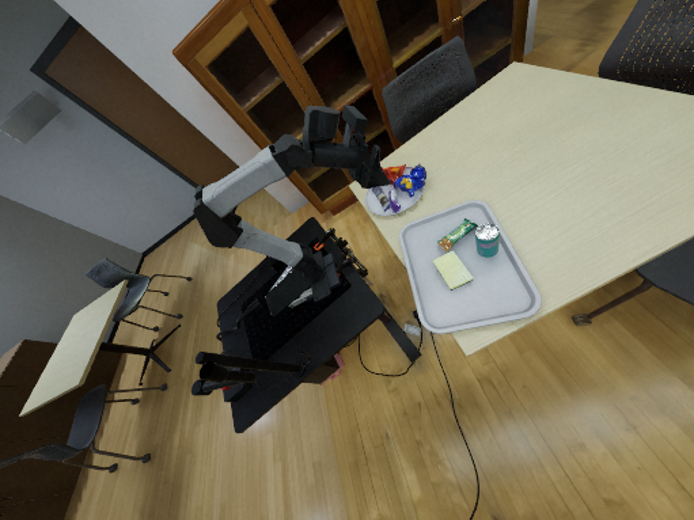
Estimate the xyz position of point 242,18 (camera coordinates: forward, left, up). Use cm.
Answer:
(107.1, 49.4, 114.5)

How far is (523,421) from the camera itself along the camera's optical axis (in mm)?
1001

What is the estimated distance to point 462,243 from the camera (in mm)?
745

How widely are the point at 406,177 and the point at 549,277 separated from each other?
57.8 cm

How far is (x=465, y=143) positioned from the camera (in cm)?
93.8

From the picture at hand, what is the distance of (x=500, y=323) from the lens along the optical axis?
1.976 feet

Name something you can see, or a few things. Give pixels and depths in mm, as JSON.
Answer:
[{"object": "green snack bar", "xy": [454, 238], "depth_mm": 741}, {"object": "gray plate", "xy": [409, 202], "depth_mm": 928}, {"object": "green soda can", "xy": [484, 232], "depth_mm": 622}, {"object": "blue chip bag", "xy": [417, 175], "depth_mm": 897}, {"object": "gray tray", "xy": [509, 289], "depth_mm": 622}]

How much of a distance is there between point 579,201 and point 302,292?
0.885 m

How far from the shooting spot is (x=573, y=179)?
677mm

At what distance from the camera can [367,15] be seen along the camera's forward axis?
1.179m

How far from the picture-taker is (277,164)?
1.598ft

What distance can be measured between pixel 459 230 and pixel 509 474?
1.053 metres

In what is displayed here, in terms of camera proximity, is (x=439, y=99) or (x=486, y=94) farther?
(x=439, y=99)

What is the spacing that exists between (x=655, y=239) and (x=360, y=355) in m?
1.314

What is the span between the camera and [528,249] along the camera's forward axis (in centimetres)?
65.0

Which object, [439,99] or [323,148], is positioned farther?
[439,99]

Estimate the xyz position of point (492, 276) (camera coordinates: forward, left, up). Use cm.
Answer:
(65.8, -41.8, -4.5)

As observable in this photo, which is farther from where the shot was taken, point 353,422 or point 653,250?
point 353,422
